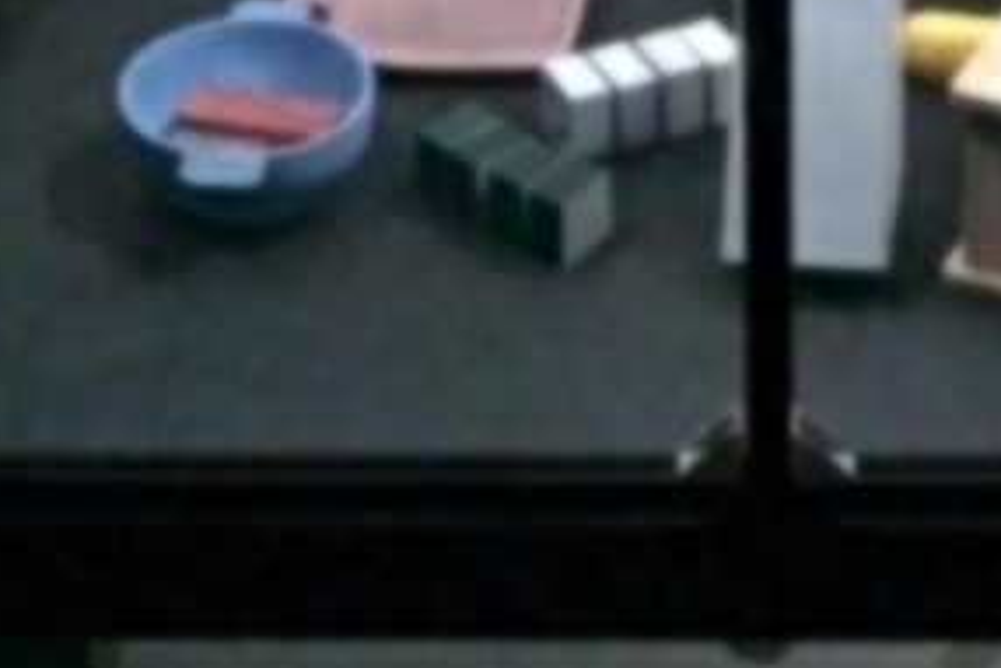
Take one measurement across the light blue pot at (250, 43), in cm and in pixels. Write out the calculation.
Actual size ≈ 12.1 cm
Edge pixels: (140, 166), (368, 63)
Size in pixels = √((368 - 140)² + (166 - 63)²) = 250 px
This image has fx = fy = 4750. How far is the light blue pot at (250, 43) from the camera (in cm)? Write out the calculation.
Distance from the camera = focal length · actual size / size in pixels = 4750 · 12.1 / 250 = 229.9 cm
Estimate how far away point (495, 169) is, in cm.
219.4
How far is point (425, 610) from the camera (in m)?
2.105
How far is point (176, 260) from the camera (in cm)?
220.5
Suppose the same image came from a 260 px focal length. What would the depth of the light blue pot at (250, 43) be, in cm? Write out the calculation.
Distance from the camera = focal length · actual size / size in pixels = 260 · 12.1 / 250 = 12.6 cm
